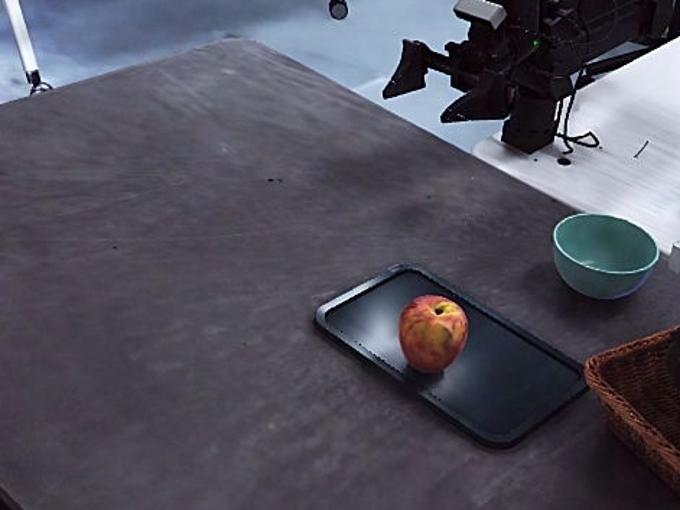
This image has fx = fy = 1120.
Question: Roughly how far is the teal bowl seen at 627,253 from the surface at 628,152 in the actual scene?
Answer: 0.29 m

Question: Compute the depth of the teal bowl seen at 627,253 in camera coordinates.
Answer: 1.29 m

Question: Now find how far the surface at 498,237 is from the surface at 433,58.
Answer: 0.24 m

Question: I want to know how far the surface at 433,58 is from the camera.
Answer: 1.40 m

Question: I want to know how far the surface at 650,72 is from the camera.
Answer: 1.73 m

